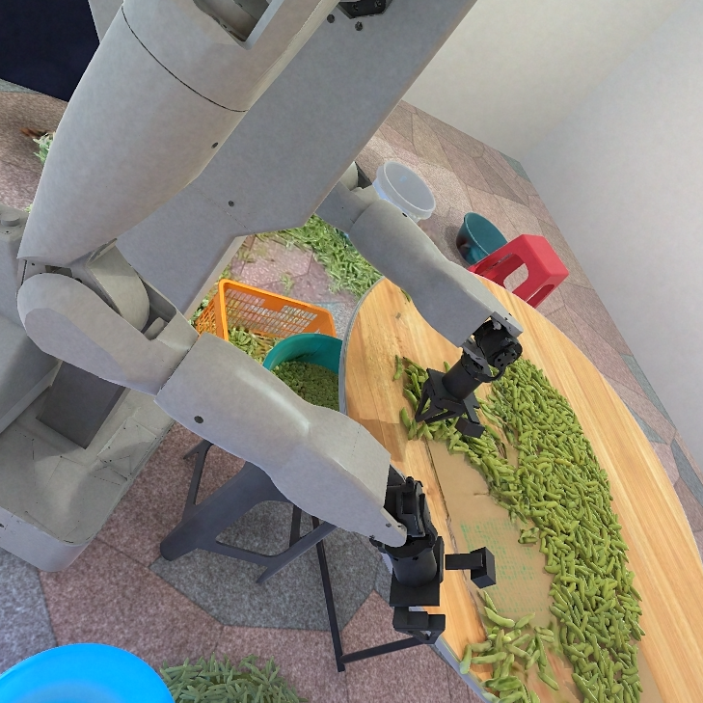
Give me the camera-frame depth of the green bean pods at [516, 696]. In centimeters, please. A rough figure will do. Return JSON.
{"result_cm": 85}
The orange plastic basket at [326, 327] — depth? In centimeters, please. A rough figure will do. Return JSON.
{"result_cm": 198}
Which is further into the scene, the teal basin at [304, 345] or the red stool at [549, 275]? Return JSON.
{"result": "red stool"}
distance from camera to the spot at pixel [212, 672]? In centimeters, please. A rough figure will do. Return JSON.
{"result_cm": 131}
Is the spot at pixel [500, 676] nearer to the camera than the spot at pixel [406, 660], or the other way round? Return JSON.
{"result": "spot at pixel [500, 676]"}
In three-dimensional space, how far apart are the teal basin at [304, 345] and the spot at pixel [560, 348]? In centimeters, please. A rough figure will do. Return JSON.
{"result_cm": 88}
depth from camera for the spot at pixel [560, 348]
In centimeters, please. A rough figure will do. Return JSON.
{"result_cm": 169}
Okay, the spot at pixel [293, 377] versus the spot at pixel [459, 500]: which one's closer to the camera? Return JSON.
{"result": "spot at pixel [459, 500]"}
